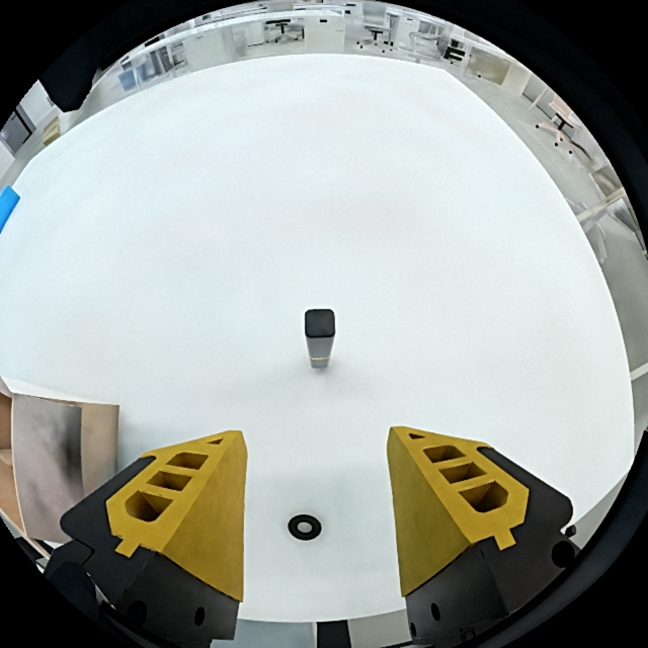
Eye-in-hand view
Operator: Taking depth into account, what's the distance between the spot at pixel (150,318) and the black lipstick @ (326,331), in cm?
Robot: 20.5
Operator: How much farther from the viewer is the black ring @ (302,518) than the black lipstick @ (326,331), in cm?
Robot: 4.6
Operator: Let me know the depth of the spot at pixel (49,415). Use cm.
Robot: 9.1
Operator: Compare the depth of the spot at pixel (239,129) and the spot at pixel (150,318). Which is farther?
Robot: spot at pixel (239,129)
